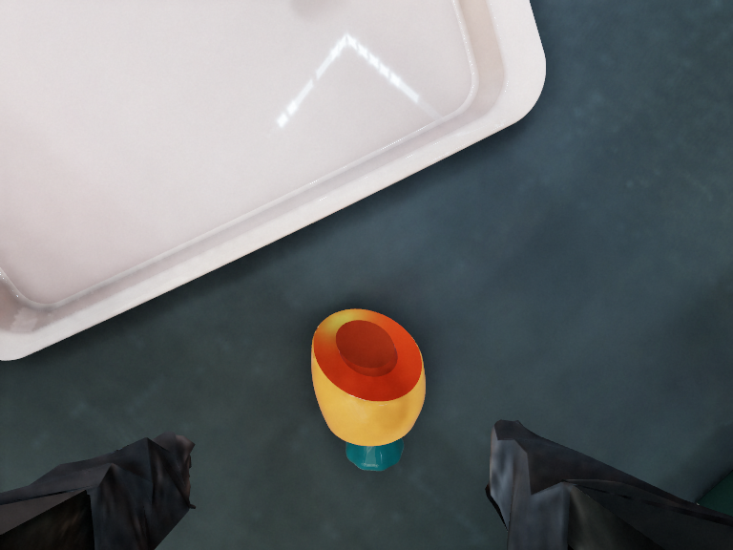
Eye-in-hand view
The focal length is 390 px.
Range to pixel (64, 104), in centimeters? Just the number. 13.7
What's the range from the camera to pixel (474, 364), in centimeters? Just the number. 14.6
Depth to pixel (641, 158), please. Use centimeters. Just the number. 14.1
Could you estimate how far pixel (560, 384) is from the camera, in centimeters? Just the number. 14.7
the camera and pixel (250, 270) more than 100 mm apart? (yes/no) yes
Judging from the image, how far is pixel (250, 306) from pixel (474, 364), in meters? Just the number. 0.086
